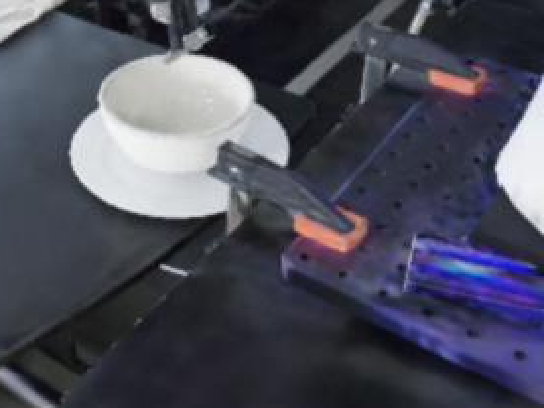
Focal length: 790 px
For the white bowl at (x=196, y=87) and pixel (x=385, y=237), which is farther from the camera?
The white bowl at (x=196, y=87)
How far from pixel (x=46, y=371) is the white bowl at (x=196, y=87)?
33.3 inches
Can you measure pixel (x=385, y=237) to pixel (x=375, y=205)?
1.2 inches
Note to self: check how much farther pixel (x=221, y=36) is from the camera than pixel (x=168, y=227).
67.8 inches
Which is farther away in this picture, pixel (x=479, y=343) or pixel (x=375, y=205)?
Pixel (x=375, y=205)
